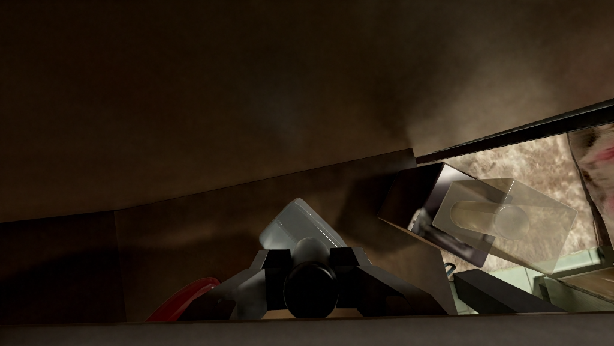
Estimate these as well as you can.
Query: What is the depth value of the spot at 370,279?
A: 2.5 in
B: 4.7 in
C: 8.9 in
Result: A
Query: Is it the case that the spot at 426,188 lies farther from the camera than the spot at 241,314?
A: Yes
B: No
Result: A
Query: Compare the depth of the square bottle at 411,196 and the spot at 327,279; which is closer to the camera?
A: the spot at 327,279
B: the square bottle at 411,196
Result: A
Query: Estimate the distance from the camera to the spot at 515,301.
A: 16.8 in
B: 29.2 in
Result: B
Query: Estimate the distance from the camera to the spot at 366,272.
A: 2.5 in
B: 1.3 in
C: 1.8 in
Result: A
Query: Quick one: depth of the spot at 537,132?
A: 2.1 in
B: 4.4 in
C: 19.5 in
D: 9.2 in
Result: D
